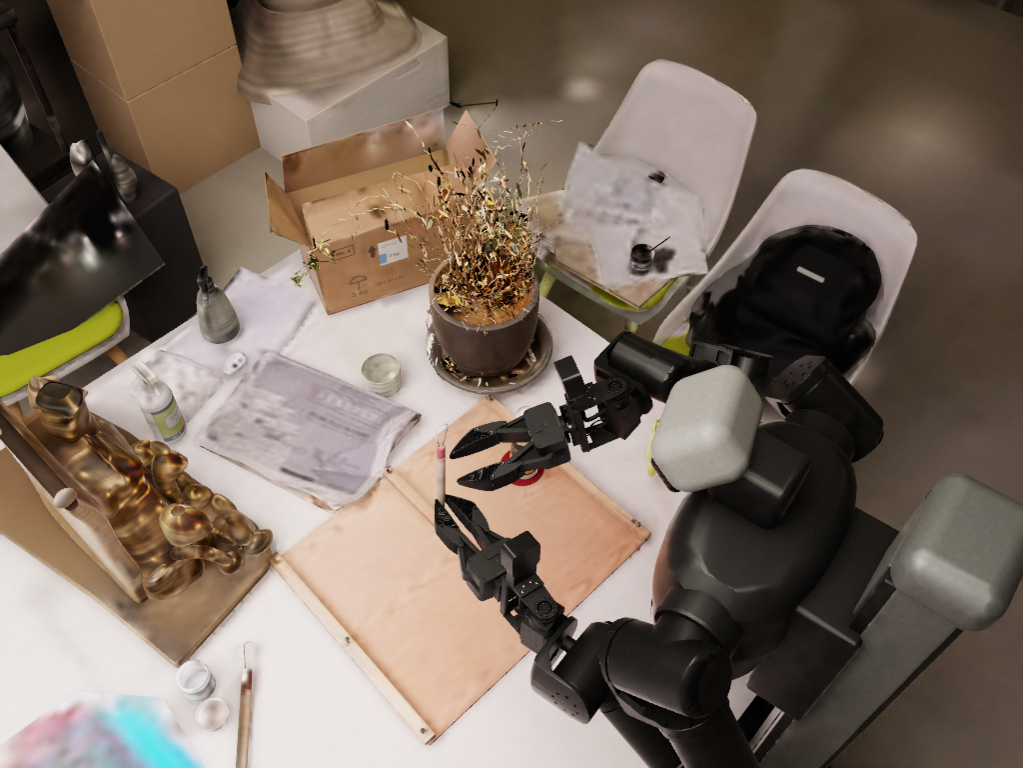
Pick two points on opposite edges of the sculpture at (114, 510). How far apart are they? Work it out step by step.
Real size: about 31.9 cm
Edge pixels: (64, 577), (165, 444)
Apparent size = sqrt((165 - 64)^2 + (577 - 444)^2) = 167 px
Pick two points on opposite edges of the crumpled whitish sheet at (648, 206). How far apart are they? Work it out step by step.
Real size: about 38.9 cm
Edge pixels: (566, 219), (699, 198)
Apparent size = sqrt((699 - 566)^2 + (219 - 198)^2) = 135 px
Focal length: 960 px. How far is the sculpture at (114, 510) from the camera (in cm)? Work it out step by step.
Distance = focal length * real size / apparent size = 960 * 31.9 / 167 = 183.4 cm
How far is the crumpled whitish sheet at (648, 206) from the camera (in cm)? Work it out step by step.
Distance = focal length * real size / apparent size = 960 * 38.9 / 135 = 276.6 cm
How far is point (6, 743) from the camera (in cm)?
161.8
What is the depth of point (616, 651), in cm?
114.7
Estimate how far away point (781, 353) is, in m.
2.396
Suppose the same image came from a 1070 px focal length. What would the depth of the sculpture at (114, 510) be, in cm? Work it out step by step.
Distance = focal length * real size / apparent size = 1070 * 31.9 / 167 = 204.4 cm
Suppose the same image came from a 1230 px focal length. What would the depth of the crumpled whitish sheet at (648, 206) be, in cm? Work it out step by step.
Distance = focal length * real size / apparent size = 1230 * 38.9 / 135 = 354.4 cm
